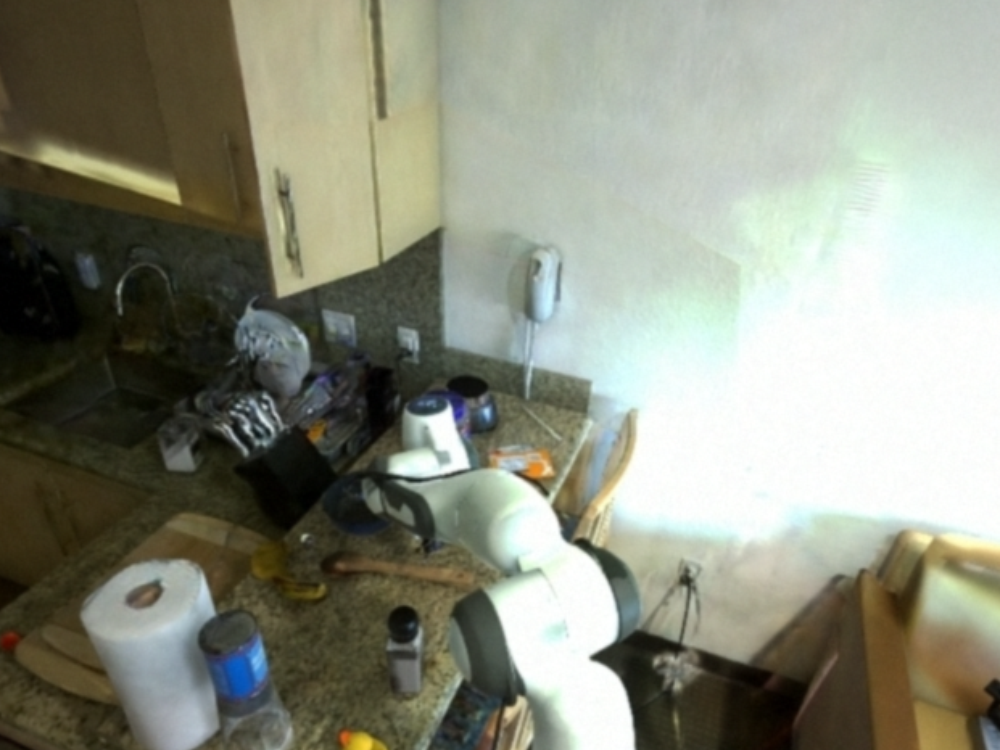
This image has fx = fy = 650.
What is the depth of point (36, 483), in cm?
190.6
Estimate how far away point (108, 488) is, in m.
1.79
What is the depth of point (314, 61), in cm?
121.4
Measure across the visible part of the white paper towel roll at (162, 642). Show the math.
Actual span ≈ 31.0 cm
Edges: (128, 566), (207, 740)
Span in pixels = sqrt((207 - 128)^2 + (740 - 566)^2) = 191 px
